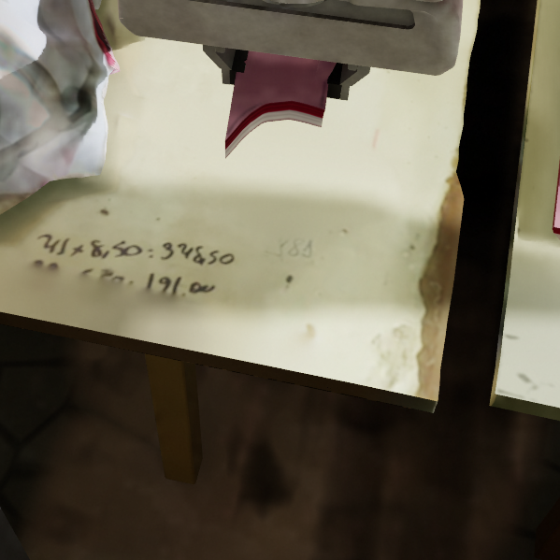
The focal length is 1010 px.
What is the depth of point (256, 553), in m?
1.53
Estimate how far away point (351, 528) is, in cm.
155.4
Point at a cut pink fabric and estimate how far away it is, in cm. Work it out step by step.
Position in the image: (280, 89)
Opposite edges: (231, 102), (323, 117)
Size in the image = √((323 − 231)² + (117 − 102)²) = 93 px
Physical size ≈ 5.9 cm
Distance from the camera = focal length × physical size ÷ size in the image = 1010 × 5.9 ÷ 93 = 64.1 cm
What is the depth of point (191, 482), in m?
1.57
